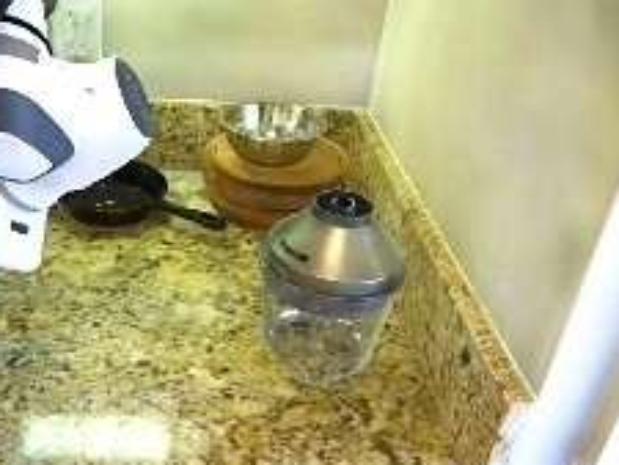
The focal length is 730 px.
**Which sits closer to the camera, the clear round container located at 301,320 or the silver metal bowl located at 268,130, in this frame?**
clear round container

**Estimate the distance that separates point 97,438 and the silver metal bowl located at 268,130. Answer in centimeters.**
53.0

**Is point 97,438 or is point 281,180 the farther one from the camera?**
point 281,180

**Point 389,463 to the clear round container located at 301,320, how far in centimeters?**
14.4

**Going by depth from the camera, is point 56,386 the nearer one relative to point 4,23?**
No.

**What depth would a depth sensor at the camera report for point 389,463 in centimeters?**
62.8

